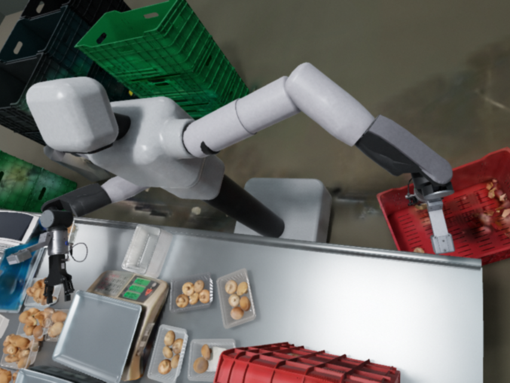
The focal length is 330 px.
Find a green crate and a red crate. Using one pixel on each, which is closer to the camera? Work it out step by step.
Green crate: pixel (180, 50), depth ≈ 174.1 cm
Red crate: pixel (504, 157), depth ≈ 143.3 cm
Comparison: 143.3 < 174.1
Answer: red crate
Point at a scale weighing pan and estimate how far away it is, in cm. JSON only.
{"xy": [88, 343], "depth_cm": 114.7}
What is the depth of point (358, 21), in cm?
237.1
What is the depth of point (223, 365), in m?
0.654
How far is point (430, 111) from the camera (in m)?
1.916
